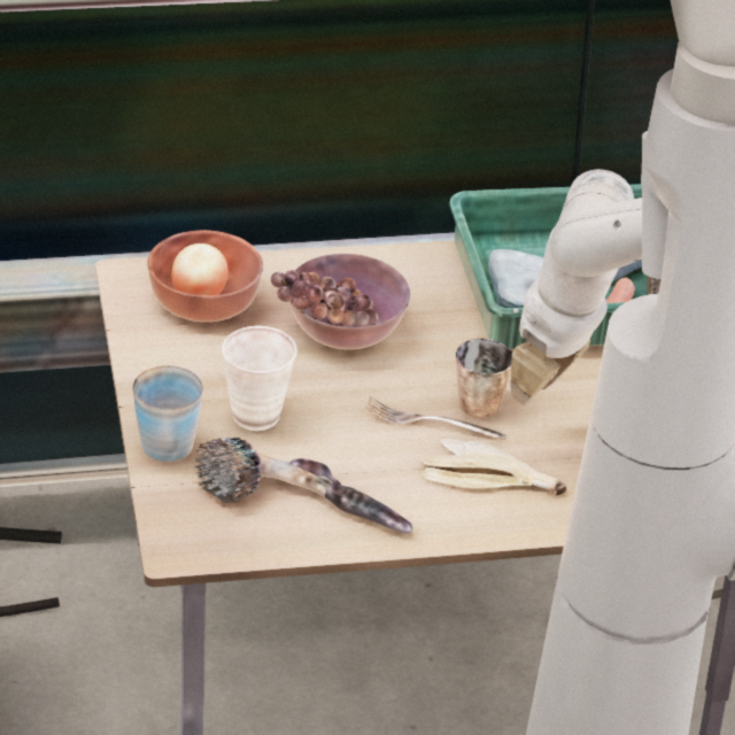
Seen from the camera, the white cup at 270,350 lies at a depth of 2.96 meters.
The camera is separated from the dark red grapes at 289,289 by 3.03 meters.
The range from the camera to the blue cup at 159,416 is 2.84 meters.
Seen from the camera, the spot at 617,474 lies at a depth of 2.32 meters.
